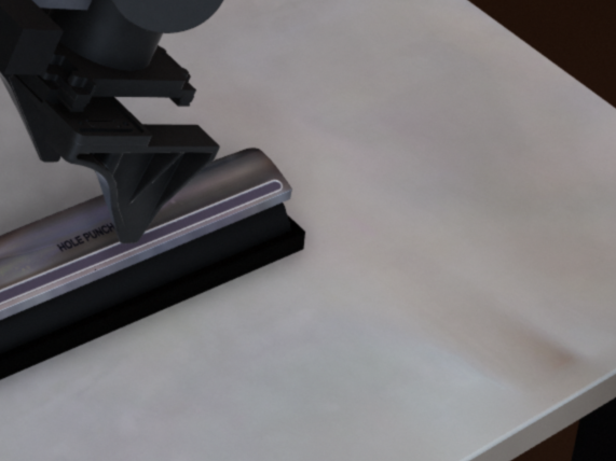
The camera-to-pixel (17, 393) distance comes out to 1.28 m.
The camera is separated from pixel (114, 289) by 1.32 m.
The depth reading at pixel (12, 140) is 1.44 m.
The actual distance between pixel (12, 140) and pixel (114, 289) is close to 0.17 m.
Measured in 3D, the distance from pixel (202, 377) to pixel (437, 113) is 0.28 m.
